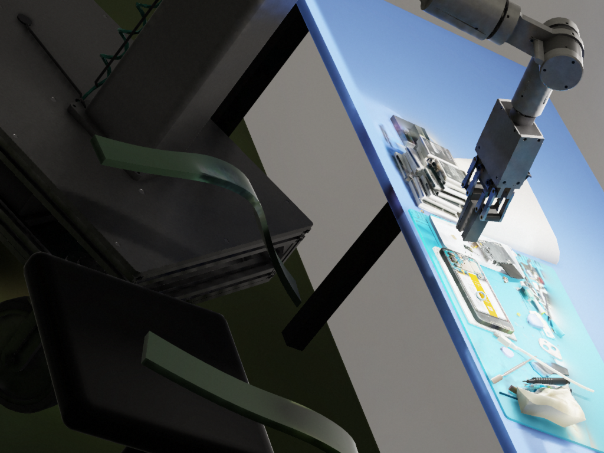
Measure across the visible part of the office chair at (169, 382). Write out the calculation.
Real size ≈ 46.3 cm
Edges: (40, 337), (356, 448)
Apparent size = √((356 - 40)² + (448 - 337)²) = 335 px
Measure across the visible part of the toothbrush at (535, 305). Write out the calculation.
Real size ≈ 9.8 cm
Edges: (521, 286), (561, 337)
Apparent size = √((561 - 521)² + (337 - 286)²) = 65 px
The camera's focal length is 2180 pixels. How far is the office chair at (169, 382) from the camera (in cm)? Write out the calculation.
Distance = focal length · real size / apparent size = 2180 · 46.3 / 335 = 301.3 cm
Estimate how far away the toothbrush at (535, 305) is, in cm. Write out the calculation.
Distance = focal length · real size / apparent size = 2180 · 9.8 / 65 = 328.7 cm
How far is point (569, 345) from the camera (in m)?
3.226
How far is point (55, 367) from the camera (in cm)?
295.9
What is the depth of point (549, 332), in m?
3.212
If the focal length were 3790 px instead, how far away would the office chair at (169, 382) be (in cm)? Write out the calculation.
Distance = focal length · real size / apparent size = 3790 · 46.3 / 335 = 523.8 cm
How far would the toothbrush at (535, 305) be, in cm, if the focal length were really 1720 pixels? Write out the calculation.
Distance = focal length · real size / apparent size = 1720 · 9.8 / 65 = 259.3 cm
